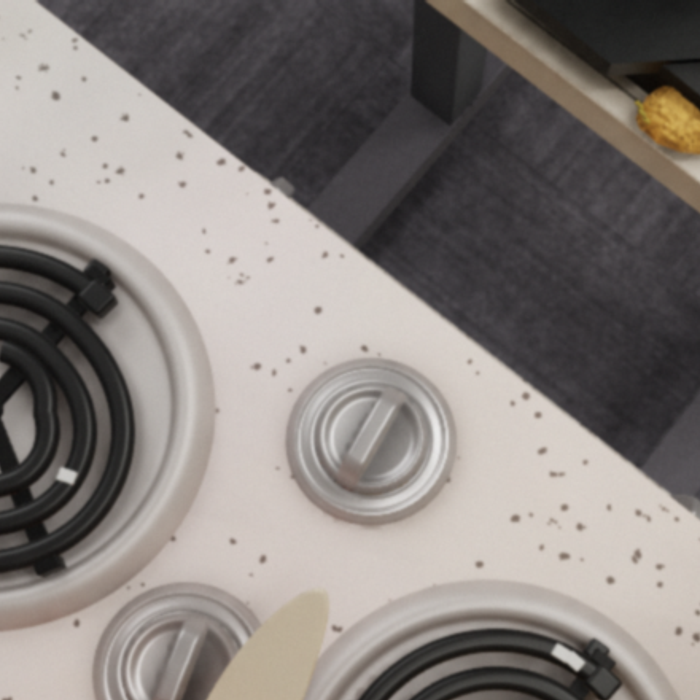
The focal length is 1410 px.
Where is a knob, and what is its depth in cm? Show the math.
Position in the image: (350, 452)
Edge pixels: (284, 441), (456, 441)
Span in the image = 456 - 284 = 172 px
Real span ≈ 5.6 cm
Depth = focal length × real span / span in the image = 1410 × 5.6 / 172 = 45.9 cm
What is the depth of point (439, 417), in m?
0.463
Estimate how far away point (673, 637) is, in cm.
46.3
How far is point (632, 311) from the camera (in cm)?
110.7
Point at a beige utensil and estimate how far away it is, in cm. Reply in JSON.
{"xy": [256, 699], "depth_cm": 38.3}
